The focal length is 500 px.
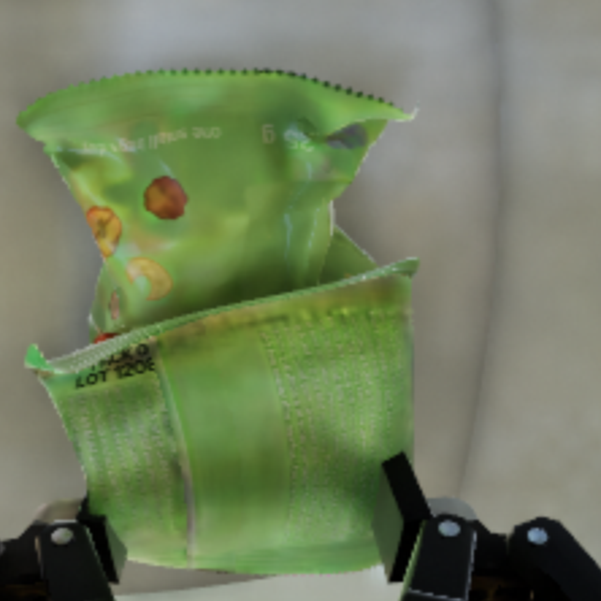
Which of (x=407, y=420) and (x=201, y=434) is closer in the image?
(x=201, y=434)

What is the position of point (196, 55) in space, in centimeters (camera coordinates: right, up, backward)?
(-2.8, 6.8, -12.4)

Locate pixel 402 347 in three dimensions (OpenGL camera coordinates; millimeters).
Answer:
(25, -11, -118)

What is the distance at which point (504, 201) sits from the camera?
0.541ft

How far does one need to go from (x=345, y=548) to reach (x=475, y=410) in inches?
3.35

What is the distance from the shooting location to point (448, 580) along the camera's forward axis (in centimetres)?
7.7

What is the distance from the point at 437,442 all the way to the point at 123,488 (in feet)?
0.423

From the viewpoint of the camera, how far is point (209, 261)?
106 millimetres

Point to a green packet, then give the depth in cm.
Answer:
(185,412), 9.5 cm

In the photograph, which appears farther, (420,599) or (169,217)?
(169,217)

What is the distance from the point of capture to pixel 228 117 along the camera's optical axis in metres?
0.100

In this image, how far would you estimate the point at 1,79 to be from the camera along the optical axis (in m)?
0.107

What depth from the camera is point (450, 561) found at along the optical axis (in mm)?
82

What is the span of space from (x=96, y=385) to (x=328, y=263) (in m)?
0.066

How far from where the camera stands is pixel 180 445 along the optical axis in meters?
0.094

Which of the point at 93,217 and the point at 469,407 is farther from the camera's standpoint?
the point at 469,407

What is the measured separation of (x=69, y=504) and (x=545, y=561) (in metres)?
0.102

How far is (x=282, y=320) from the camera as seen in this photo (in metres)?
0.110
